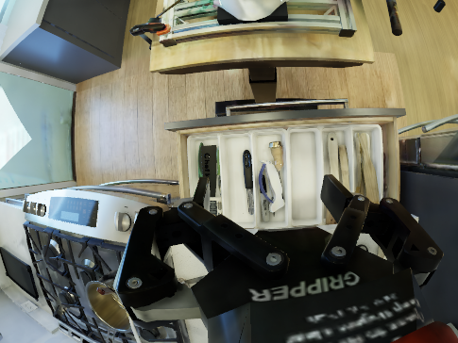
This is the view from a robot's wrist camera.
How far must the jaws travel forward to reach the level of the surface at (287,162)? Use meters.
0.388 m

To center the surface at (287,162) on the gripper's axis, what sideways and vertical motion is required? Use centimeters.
right: 12.9 cm, down: 13.4 cm

